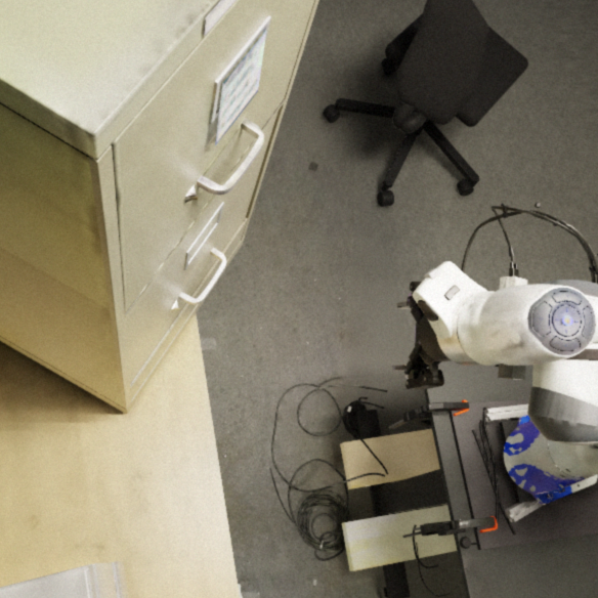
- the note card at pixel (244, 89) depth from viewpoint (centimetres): 59
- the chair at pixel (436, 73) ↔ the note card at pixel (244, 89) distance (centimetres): 152
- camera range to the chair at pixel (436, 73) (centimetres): 196
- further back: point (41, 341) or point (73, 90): point (41, 341)
